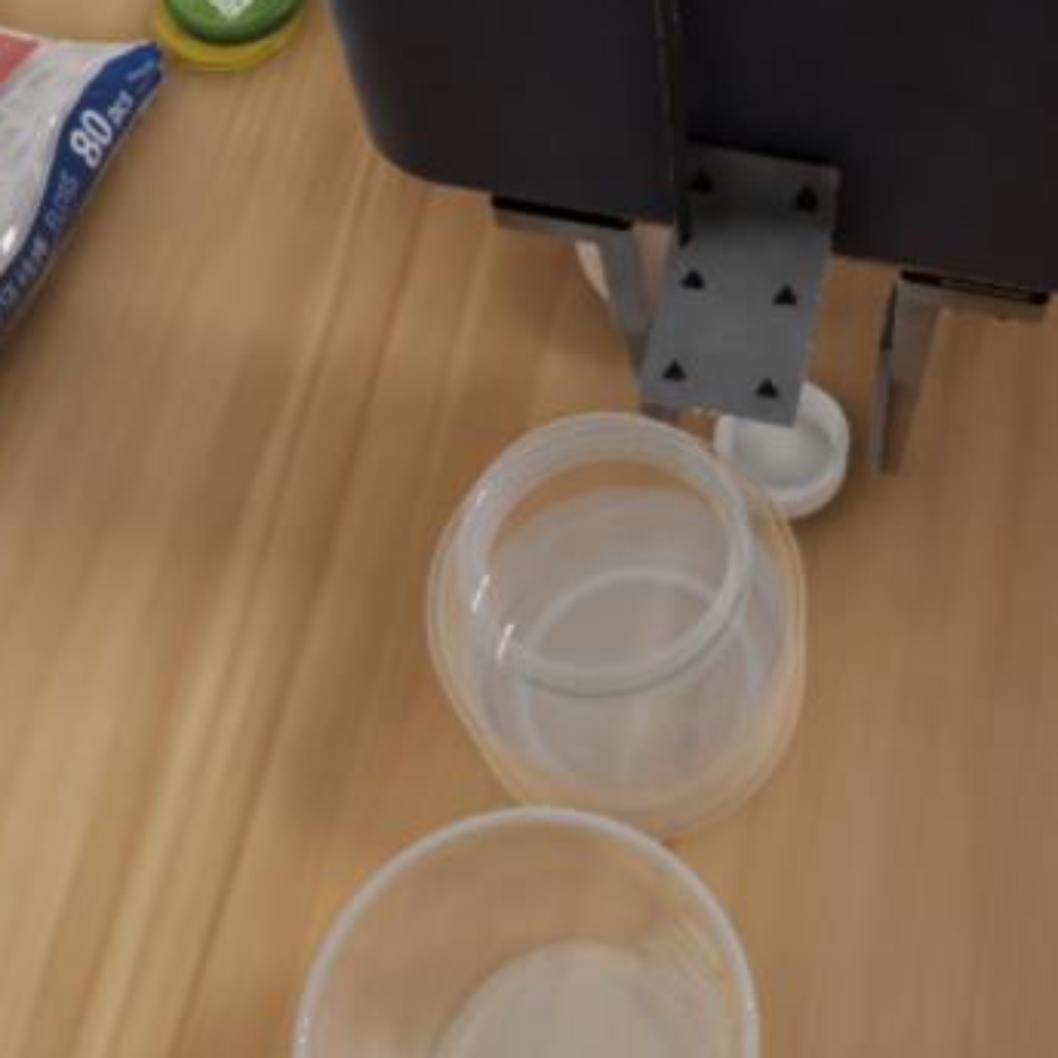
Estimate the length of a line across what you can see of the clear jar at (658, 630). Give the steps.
Real size ≈ 7.7 cm
Edge pixels: (431, 571), (805, 669)
Size in the image = √((805 - 431)² + (669 - 571)²) = 387 px
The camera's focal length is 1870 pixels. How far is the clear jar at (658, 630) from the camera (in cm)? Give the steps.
Distance from the camera = focal length × real size / size in the image = 1870 × 7.7 / 387 = 37.2 cm
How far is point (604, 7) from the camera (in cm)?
28.7
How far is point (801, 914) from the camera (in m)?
0.400
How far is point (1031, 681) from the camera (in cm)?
42.3
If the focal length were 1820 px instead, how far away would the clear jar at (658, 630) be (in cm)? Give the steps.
Distance from the camera = focal length × real size / size in the image = 1820 × 7.7 / 387 = 36.2 cm
